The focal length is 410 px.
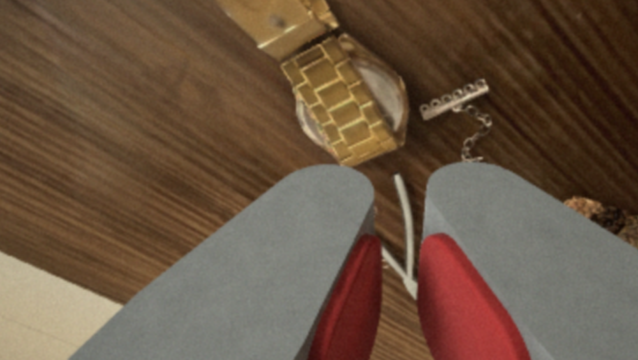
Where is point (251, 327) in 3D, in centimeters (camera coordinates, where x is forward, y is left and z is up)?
(5.5, 0.9, -1.9)

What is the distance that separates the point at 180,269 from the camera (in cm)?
6.4

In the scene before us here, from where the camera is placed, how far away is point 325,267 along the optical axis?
62mm

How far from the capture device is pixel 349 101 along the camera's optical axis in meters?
0.14

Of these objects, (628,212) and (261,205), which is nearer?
(261,205)

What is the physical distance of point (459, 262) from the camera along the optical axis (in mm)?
62

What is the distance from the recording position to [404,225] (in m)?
0.19

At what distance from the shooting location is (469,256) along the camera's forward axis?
0.202 ft

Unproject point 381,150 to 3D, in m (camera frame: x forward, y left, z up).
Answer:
(0.157, -0.025, 0.011)

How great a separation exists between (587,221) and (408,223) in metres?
0.12

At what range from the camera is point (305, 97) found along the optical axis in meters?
0.14

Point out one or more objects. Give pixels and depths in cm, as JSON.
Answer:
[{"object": "silver pliers", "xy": [413, 290], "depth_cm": 21.7}, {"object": "bracelet end bar", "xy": [452, 105], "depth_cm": 15.1}]

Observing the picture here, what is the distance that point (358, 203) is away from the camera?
0.07 m

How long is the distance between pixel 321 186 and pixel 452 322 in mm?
33

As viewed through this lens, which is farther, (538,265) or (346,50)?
(346,50)

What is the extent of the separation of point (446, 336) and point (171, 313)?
0.150 feet

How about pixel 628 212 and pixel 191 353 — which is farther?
pixel 628 212

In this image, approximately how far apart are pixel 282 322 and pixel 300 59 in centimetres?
10.2
